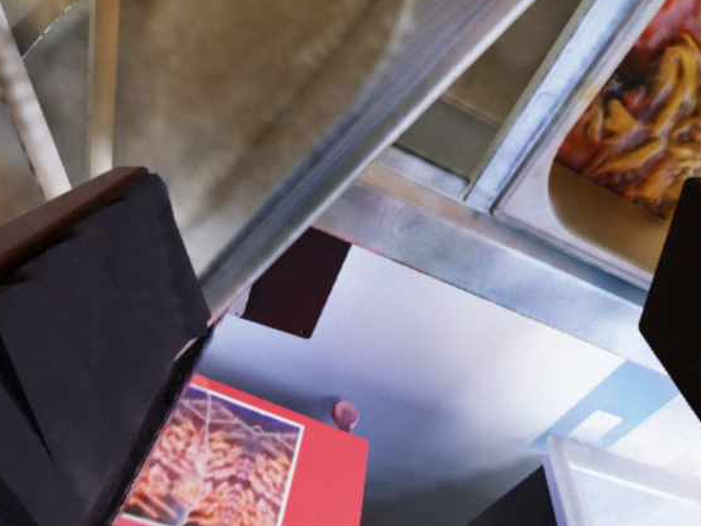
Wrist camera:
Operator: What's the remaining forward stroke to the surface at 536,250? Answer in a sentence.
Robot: The remaining forward travel before the fingers are even with the surface at 536,250 is 21.0 cm.
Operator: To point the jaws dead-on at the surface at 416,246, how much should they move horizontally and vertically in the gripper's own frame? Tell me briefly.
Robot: You'd move 0.4 cm to the right and 11.3 cm down.
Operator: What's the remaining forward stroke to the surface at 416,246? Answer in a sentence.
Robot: The remaining forward travel before the fingers are even with the surface at 416,246 is 20.6 cm.
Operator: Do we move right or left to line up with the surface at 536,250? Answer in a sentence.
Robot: Horizontally, the surface at 536,250 is offset from the gripper to the right.
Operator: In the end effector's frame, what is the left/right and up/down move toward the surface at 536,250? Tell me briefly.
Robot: It's 8.5 cm to the right and 11.7 cm down.
